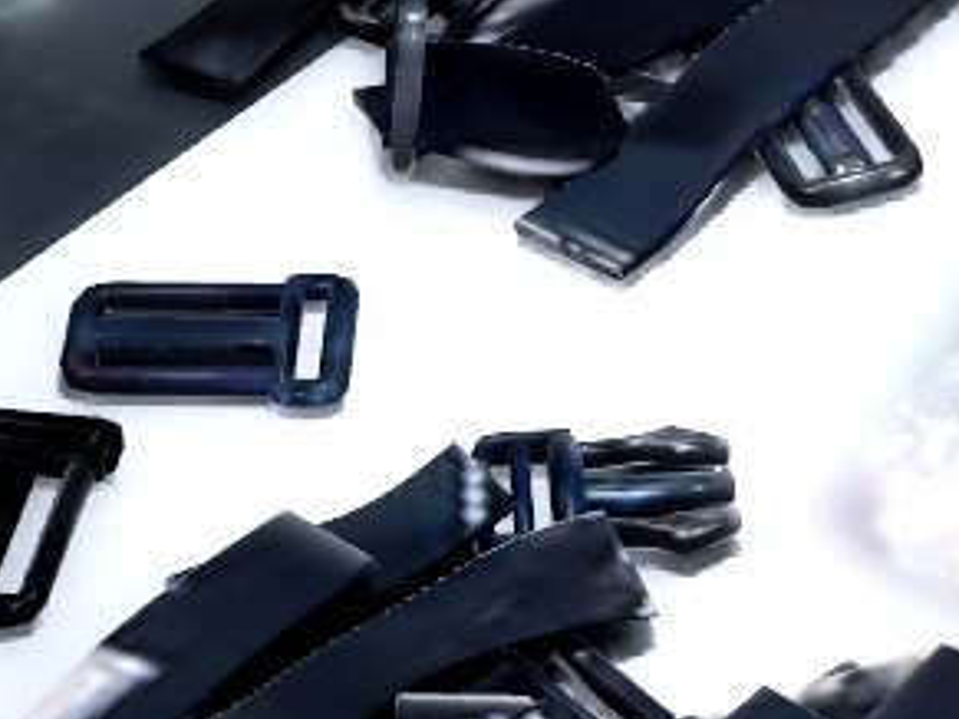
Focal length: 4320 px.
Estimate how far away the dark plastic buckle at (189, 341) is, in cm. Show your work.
Physical size ≈ 4.4 cm
Endpoints: (62, 341), (355, 341)
Size in the image = 355 - 62 = 293 px
Distance from the camera = focal length × physical size / size in the image = 4320 × 4.4 / 293 = 64.9 cm
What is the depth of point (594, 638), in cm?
60.7
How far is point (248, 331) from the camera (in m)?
0.653
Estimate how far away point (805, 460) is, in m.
0.639
